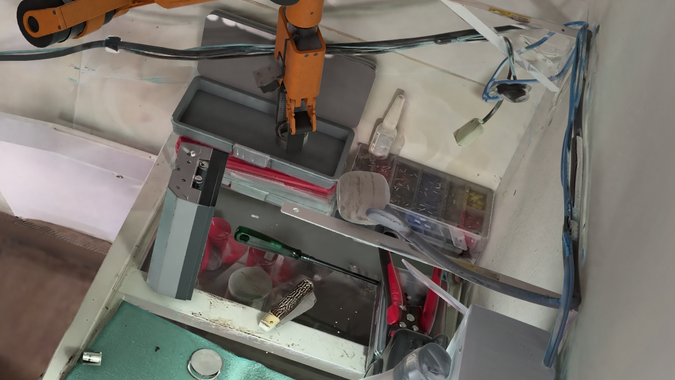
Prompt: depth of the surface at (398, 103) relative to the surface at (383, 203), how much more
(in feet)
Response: Approximately 1.8 feet.

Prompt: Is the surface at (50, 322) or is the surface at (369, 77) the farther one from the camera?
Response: The surface at (50, 322) is further.

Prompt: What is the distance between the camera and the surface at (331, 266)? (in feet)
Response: I'd estimate 4.9 feet.

